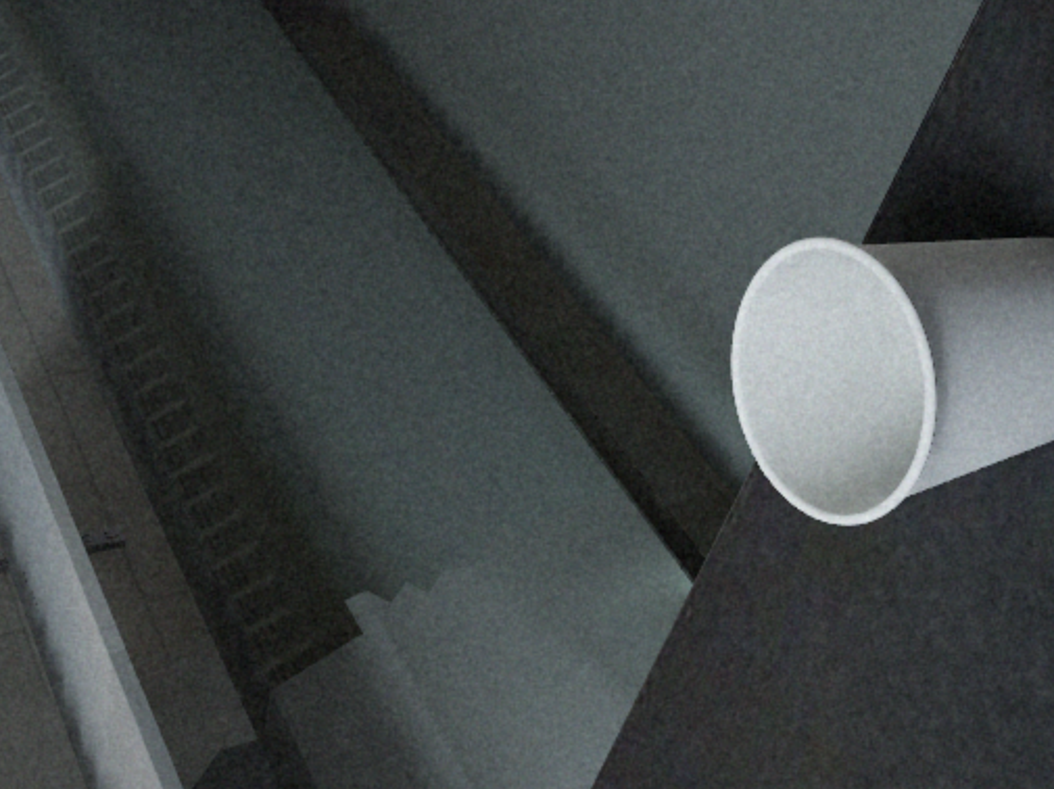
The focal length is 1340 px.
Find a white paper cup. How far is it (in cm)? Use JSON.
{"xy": [867, 370], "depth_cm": 43.7}
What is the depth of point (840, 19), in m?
1.509
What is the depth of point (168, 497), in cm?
155.8
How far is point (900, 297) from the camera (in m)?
0.351
